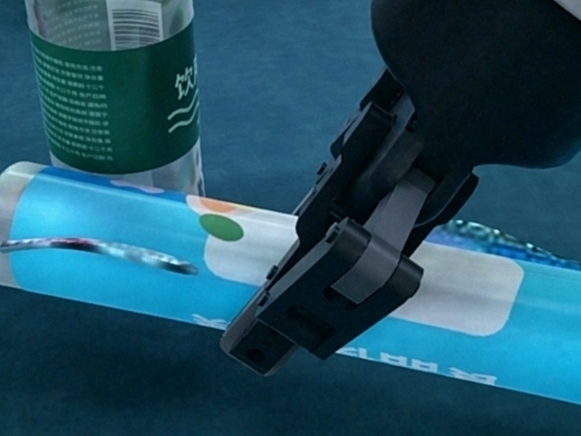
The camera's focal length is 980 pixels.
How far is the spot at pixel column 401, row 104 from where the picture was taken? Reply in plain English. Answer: Roughly 291 millimetres from the viewpoint.
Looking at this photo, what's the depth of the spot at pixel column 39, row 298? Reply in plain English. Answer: About 436 millimetres from the camera.
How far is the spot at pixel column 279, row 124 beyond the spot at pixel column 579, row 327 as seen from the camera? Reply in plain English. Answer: 247 millimetres.
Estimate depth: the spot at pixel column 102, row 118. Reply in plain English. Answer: Roughly 385 millimetres.
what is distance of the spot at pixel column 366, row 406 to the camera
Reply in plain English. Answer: It's roughly 385 millimetres from the lens.
